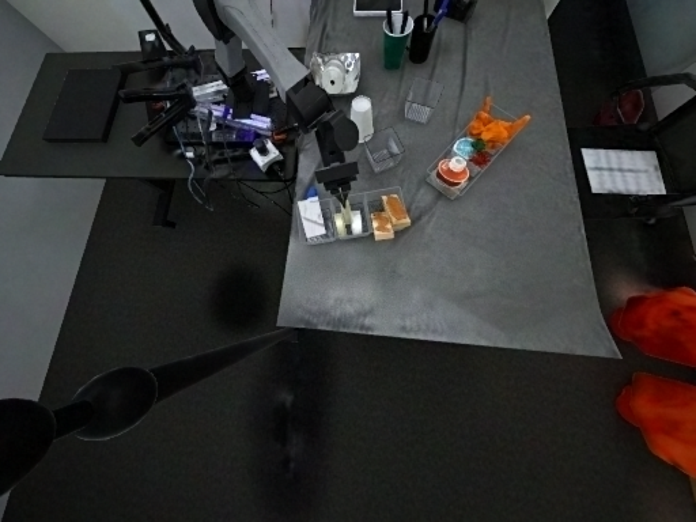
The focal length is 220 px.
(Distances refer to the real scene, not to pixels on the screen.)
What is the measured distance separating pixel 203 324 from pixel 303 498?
114.8cm

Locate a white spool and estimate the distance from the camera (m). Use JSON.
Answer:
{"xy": [332, 82], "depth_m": 0.791}

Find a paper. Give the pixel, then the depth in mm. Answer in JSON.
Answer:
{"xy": [601, 163], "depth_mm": 988}

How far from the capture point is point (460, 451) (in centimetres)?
118.4

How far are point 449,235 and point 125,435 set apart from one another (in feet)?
6.840

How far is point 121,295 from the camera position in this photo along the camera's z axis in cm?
146.9

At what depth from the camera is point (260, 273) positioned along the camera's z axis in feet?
4.753

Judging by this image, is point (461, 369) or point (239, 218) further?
point (239, 218)

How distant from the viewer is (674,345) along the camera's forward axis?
996 mm

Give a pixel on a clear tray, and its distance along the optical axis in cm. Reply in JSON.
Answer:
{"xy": [373, 147], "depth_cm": 73.4}

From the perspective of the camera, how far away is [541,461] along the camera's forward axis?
3.792ft

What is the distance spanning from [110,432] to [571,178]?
1.101 meters

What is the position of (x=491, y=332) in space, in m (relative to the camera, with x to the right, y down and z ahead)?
(0.413, 0.206, 0.623)

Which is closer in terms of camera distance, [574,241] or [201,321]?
[574,241]

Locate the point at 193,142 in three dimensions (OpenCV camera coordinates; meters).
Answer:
(-0.571, -0.440, 0.800)

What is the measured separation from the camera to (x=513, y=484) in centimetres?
114.2

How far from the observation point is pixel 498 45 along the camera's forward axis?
828 mm

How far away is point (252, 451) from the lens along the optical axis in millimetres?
1238

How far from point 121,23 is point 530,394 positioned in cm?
312.7

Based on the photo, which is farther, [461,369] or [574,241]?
[461,369]
